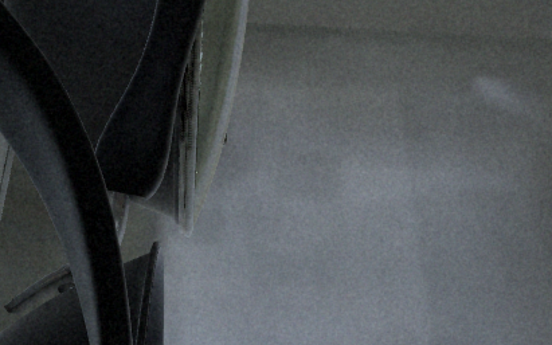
**Can you tell me which is farther away, the spot at pixel (x=74, y=15) or the spot at pixel (x=90, y=226)? Tell me briefly.**
The spot at pixel (x=74, y=15), I'd say.

**Please compute the straight-line distance between the spot at pixel (x=55, y=338) and the spot at pixel (x=149, y=277). Use centimetres. Tell me briefly.**
Straight line: 2.9 cm.

**From the camera's viewpoint, is the spot at pixel (x=55, y=338) closer in than the spot at pixel (x=112, y=258)? (Y/N)**
N.

**From the camera's point of view, which is nearer: the spot at pixel (x=149, y=277) or the spot at pixel (x=47, y=11)? Tell me briefly.**
The spot at pixel (x=149, y=277).

**What distance separates the spot at pixel (x=144, y=86) from the camera, in centimetres? Tell me briefly.**
Roughly 37.0 cm from the viewpoint.

**Length of the straight line joining the spot at pixel (x=74, y=15) and the spot at pixel (x=90, y=226), in centimetres? Tell me briefly.**
The distance is about 36.7 cm.

